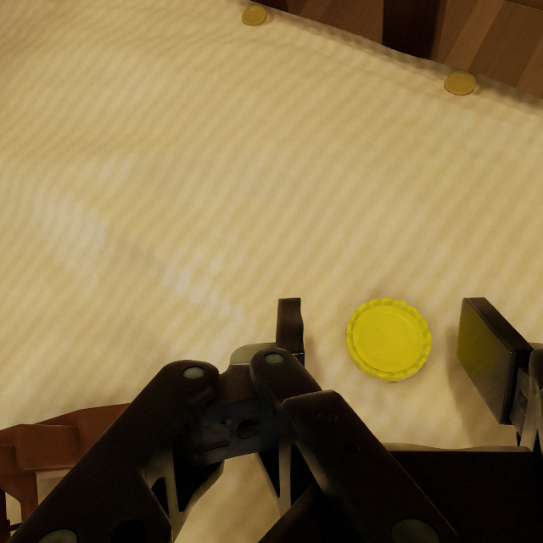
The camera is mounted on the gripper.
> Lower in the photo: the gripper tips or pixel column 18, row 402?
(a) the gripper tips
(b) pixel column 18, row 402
b
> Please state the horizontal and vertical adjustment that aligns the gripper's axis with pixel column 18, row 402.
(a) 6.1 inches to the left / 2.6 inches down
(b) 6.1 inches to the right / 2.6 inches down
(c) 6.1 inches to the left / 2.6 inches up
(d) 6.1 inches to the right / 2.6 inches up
a
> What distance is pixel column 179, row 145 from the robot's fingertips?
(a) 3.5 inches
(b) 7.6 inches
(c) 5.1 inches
c
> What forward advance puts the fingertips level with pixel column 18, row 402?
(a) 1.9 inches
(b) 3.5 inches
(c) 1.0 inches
a
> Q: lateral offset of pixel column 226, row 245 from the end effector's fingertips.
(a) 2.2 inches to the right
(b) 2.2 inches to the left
b
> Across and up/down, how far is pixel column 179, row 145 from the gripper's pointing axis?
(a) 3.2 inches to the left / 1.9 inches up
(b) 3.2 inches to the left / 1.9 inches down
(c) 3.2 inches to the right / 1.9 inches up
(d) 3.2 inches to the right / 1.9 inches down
a
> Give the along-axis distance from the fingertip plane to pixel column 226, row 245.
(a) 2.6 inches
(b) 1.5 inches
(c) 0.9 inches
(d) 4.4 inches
a
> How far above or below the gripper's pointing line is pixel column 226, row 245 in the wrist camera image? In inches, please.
0.3 inches up
